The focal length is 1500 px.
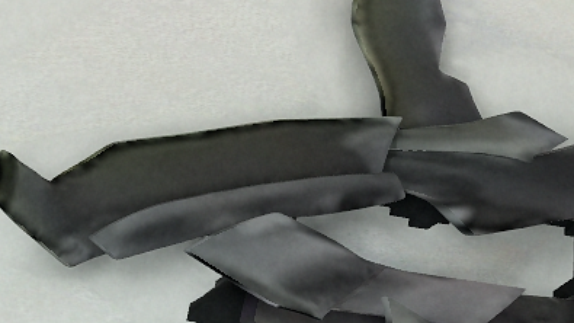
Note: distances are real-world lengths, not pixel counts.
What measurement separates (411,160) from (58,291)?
187mm

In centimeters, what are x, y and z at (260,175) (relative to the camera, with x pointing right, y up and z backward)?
(-1.3, -0.7, -74.8)

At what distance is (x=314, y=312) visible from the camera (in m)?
0.68

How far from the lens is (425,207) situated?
2.480 feet

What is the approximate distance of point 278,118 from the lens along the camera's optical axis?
79.5 centimetres

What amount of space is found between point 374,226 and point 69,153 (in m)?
0.16

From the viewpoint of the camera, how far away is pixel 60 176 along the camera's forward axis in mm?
734

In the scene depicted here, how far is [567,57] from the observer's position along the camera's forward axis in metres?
0.84

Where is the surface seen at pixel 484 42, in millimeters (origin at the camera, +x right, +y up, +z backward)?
(111, 67, -841)

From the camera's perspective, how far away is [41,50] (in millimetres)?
810

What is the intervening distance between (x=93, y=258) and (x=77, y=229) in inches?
0.62

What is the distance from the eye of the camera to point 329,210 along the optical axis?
738mm

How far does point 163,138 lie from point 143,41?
0.298 ft

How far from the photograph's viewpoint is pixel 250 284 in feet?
2.24

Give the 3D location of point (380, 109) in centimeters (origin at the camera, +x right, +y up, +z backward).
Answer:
(5.0, 2.8, -80.4)

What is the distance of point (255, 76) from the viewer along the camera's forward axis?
811 millimetres
